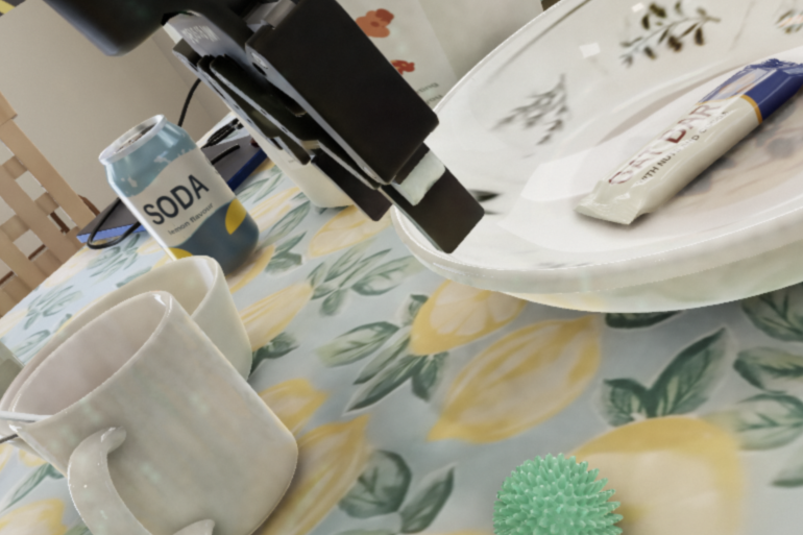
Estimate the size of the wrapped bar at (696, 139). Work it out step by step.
True size ≈ 12.5 cm
Edge pixels: (598, 217), (795, 62)
Apparent size = √((795 - 598)² + (217 - 62)²) = 251 px
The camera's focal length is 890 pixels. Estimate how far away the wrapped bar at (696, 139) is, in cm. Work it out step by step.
Depth = focal length · true size / apparent size = 890 · 12.5 / 251 = 44.3 cm
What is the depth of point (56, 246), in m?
1.305
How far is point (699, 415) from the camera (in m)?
0.319
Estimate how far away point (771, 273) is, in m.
0.295
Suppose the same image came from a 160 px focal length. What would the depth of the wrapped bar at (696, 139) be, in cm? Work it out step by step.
Depth = focal length · true size / apparent size = 160 · 12.5 / 251 = 8.0 cm
